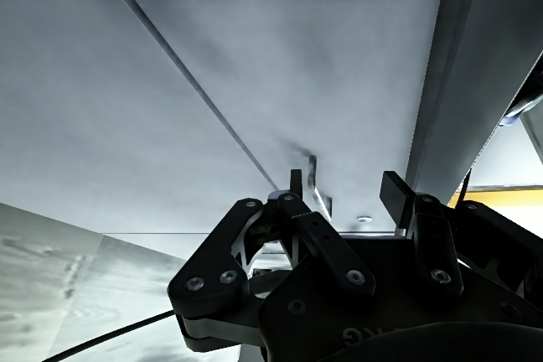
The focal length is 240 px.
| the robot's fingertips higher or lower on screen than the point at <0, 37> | Lower |
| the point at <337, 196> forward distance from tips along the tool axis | 11.6 centimetres |
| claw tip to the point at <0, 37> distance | 23.2 centimetres |
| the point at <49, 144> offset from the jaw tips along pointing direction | 8.8 centimetres |
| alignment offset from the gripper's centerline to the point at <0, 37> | 21.4 centimetres to the left, 8.9 centimetres up |
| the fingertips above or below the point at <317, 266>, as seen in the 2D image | Above |
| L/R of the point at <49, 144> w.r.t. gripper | Left |
